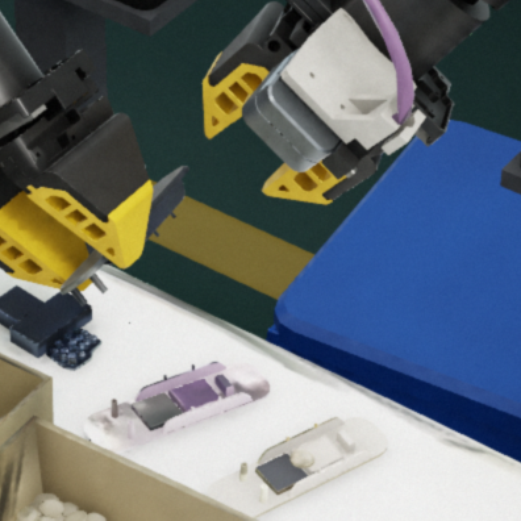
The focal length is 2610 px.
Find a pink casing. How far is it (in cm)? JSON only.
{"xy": [150, 419], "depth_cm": 134.2}
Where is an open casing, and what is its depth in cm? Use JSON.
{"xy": [269, 482], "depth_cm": 130.7}
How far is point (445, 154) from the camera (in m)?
2.08
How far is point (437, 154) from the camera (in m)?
2.08
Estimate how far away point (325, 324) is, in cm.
192.0
